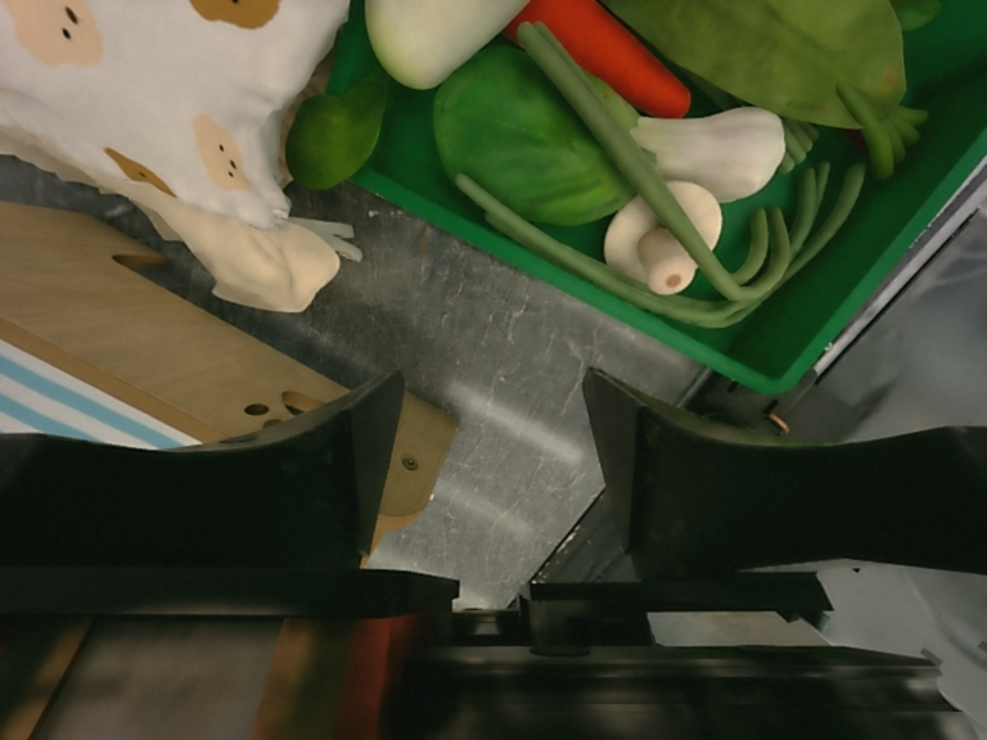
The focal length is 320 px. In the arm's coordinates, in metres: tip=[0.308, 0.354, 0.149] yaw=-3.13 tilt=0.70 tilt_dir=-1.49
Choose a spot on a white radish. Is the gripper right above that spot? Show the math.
White radish: at (402, 40)
Going straight down, the gripper lands at: (505, 319)
Gap right in the image ≈ -0.052 m
Gap up in the image ≈ 0.162 m
Image right, in the arm's axes = (cos(yaw), sin(yaw)) = (cos(-3.13), sin(-3.13)) = (-1.000, -0.012)
Image up, in the arm's axes = (-sin(yaw), cos(yaw)) = (0.012, -1.000)
Move = gap right × image right + gap up × image up = -0.052 × (-1.000, -0.012) + 0.162 × (0.012, -1.000) = (0.054, -0.161) m
Goal = tip + move = (0.308, 0.354) + (0.054, -0.161) = (0.362, 0.193) m
Length of the move = √(0.054² + (-0.161)²) = 0.170 m
Lined up (within 0.02 m)? 0.170 ≥ 0.02, so no
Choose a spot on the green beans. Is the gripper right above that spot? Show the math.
Green beans: at (594, 108)
Going straight down, the gripper lands at: (505, 319)
Gap right in the image ≈ 0.053 m
Gap up in the image ≈ 0.128 m
Image right, in the arm's axes = (cos(yaw), sin(yaw)) = (cos(-3.13), sin(-3.13)) = (-1.000, -0.012)
Image up, in the arm's axes = (-sin(yaw), cos(yaw)) = (0.012, -1.000)
Move = gap right × image right + gap up × image up = 0.053 × (-1.000, -0.012) + 0.128 × (0.012, -1.000) = (-0.051, -0.129) m
Goal = tip + move = (0.308, 0.354) + (-0.051, -0.129) = (0.257, 0.225) m
Length of the move = √((-0.051)² + (-0.129)²) = 0.139 m
Lined up (within 0.02 m)? 0.139 ≥ 0.02, so no
